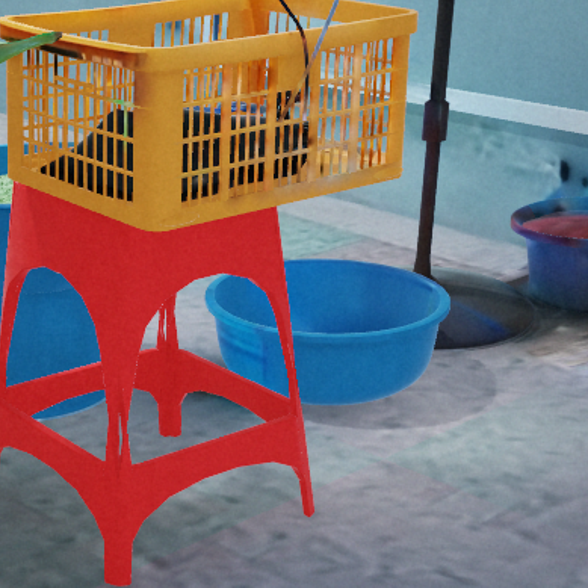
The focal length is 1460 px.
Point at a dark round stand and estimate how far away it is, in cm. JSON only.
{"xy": [473, 322], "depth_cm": 256.2}
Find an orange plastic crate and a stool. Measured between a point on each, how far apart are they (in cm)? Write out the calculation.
Orange plastic crate: at (354, 170), depth ≈ 181.0 cm
Stool: at (62, 235), depth ≈ 179.3 cm
Offset in the image plane ≈ 37.1 cm
Depth offset = 181.0 - 179.3 = 1.7 cm
Distance = √(offset in the image plane² + depth offset²) = √(37.1² + 1.7²) = 37.1 cm
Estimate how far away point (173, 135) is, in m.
1.605
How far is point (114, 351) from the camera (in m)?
1.743
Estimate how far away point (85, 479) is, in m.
1.805
